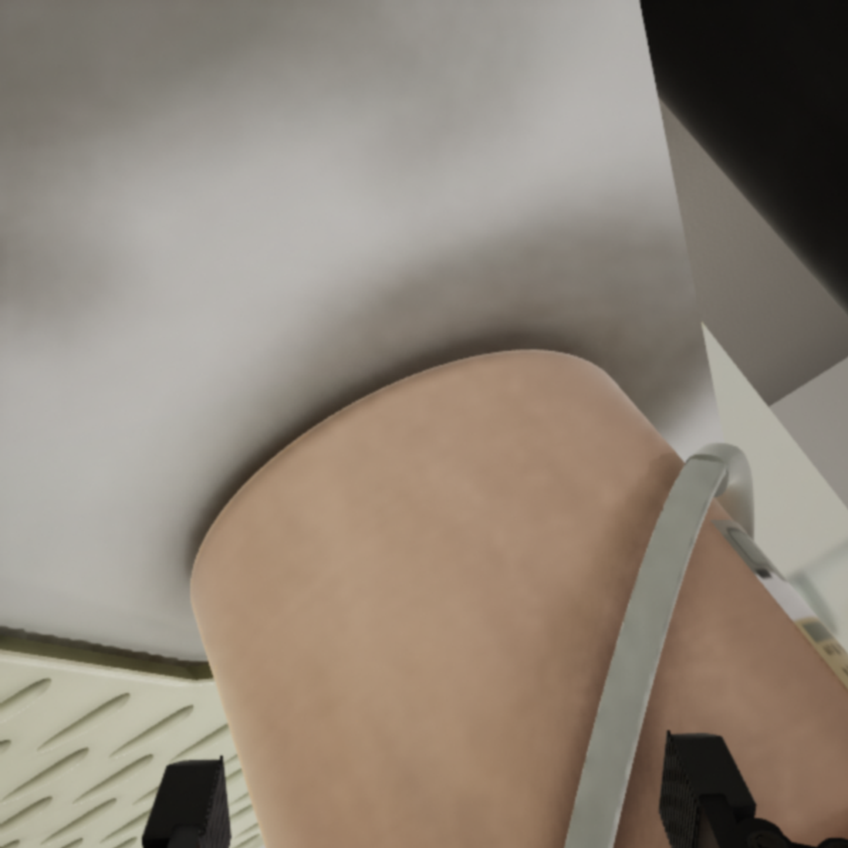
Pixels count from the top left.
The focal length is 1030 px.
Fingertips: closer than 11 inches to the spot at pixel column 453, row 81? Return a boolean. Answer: True
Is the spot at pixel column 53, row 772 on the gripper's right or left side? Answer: left
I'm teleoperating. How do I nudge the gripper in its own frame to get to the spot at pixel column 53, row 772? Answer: Left: 5.2 inches, down: 5.2 inches, forward: 6.4 inches
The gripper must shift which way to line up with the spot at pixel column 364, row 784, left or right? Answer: left
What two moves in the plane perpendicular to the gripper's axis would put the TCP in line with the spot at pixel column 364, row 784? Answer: Left: 0.6 inches, down: 1.6 inches
